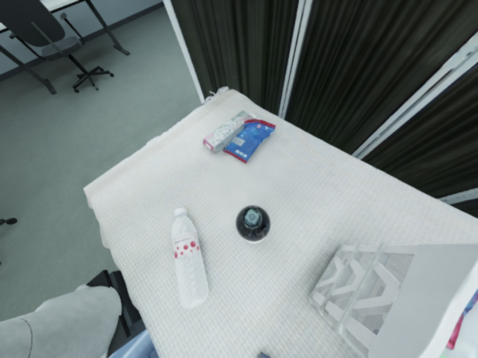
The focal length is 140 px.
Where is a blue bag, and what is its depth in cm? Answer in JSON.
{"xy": [243, 151], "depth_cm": 48.1}
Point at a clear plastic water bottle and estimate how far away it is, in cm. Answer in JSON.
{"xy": [187, 278], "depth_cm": 29.9}
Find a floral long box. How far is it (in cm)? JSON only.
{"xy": [216, 138], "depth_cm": 49.4}
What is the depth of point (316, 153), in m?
0.47
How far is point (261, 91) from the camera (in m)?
0.80
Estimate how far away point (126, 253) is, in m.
0.39
